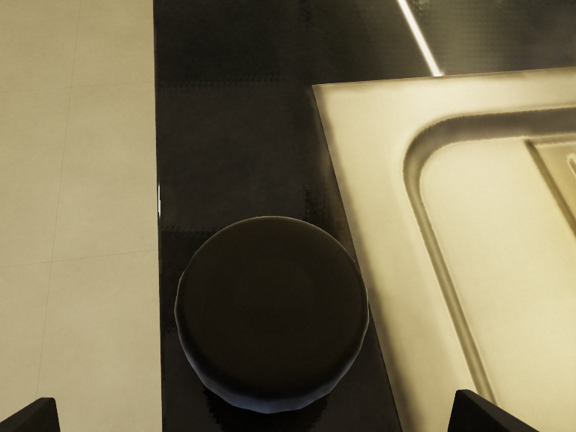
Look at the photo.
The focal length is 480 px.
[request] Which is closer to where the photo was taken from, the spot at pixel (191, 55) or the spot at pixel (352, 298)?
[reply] The spot at pixel (352, 298).
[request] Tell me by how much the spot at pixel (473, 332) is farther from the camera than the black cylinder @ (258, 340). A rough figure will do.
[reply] Just about 7 cm.
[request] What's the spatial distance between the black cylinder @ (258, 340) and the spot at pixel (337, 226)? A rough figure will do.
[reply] Somewhere around 9 cm.
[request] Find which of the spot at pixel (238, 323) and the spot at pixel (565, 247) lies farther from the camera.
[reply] The spot at pixel (565, 247) is further.
